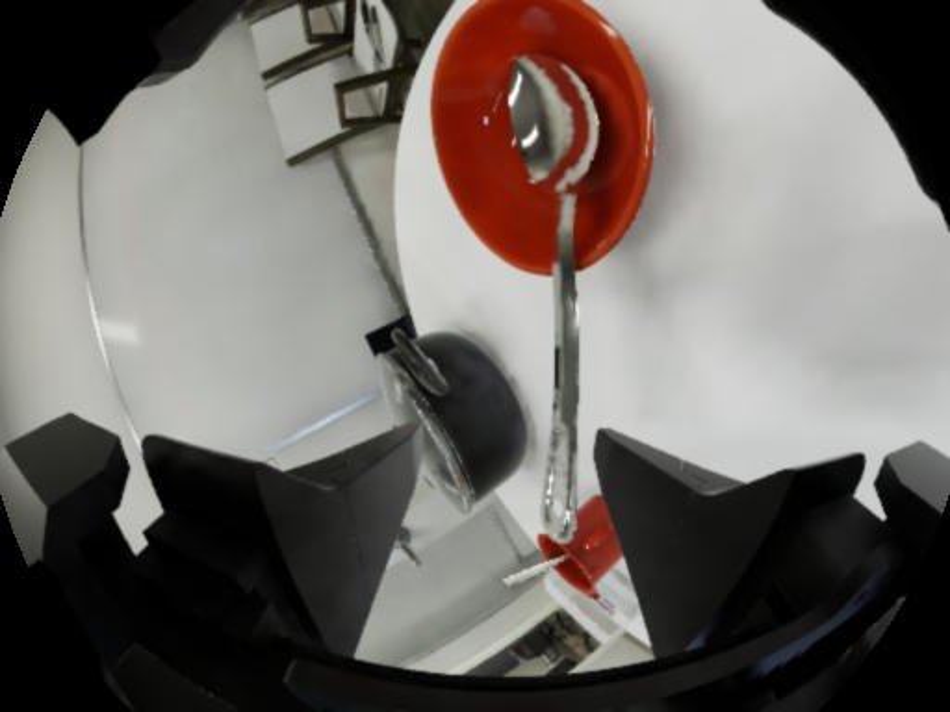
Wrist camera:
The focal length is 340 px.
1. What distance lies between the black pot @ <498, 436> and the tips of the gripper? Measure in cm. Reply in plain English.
The distance separating the black pot @ <498, 436> from the fingertips is 27 centimetres.
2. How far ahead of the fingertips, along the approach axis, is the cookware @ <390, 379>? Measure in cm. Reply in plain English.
The approach depth from the fingertips to the cookware @ <390, 379> is about 27 centimetres.
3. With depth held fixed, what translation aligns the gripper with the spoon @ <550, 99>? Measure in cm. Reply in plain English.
The lateral and vertical move bringing the gripper in line with the spoon @ <550, 99> is 3 centimetres right and 17 centimetres up.
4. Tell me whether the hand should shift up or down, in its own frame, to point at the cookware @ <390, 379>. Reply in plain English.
In the end effector's frame, the vertical direction toward the cookware @ <390, 379> is down.
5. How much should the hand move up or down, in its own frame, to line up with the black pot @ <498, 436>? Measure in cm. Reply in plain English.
The gripper's vertical error to the black pot @ <498, 436>, expressed in its own frame, is 12 centimetres down.
